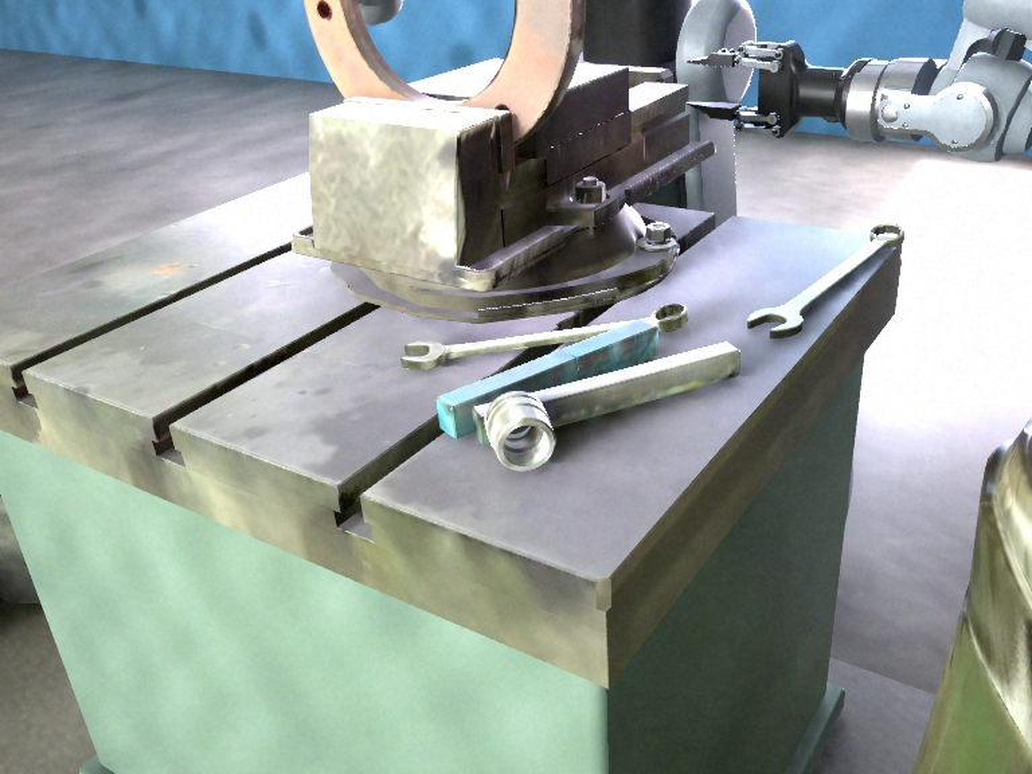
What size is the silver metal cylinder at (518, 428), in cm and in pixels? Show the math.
Physical size ≈ 5.0 cm
Opposite edges: (502, 395), (538, 467)
Size in the image = √((538 - 502)² + (467 - 395)²) = 80 px
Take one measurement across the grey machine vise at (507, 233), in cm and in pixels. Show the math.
Physical size ≈ 16.3 cm
Opposite edges: (494, 110), (517, 319)
Size in the image = √((517 - 494)² + (319 - 110)²) = 210 px
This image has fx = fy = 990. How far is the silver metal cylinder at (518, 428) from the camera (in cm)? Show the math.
Depth = focal length × physical size / size in the image = 990 × 5.0 / 80 = 61.9 cm
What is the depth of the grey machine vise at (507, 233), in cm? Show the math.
Depth = focal length × physical size / size in the image = 990 × 16.3 / 210 = 76.8 cm
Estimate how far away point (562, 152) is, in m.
0.833
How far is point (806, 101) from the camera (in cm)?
98.0
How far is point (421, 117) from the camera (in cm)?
76.3
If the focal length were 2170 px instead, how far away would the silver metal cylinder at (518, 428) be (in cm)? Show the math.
Depth = focal length × physical size / size in the image = 2170 × 5.0 / 80 = 135.6 cm
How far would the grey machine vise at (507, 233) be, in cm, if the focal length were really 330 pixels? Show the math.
Depth = focal length × physical size / size in the image = 330 × 16.3 / 210 = 25.6 cm
